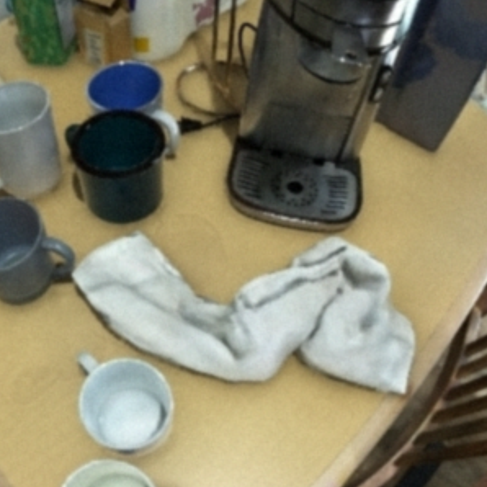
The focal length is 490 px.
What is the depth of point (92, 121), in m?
0.531
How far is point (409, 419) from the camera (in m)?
1.178
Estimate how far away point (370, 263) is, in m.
0.446
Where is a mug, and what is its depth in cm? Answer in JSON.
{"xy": [144, 397], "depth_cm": 45.9}
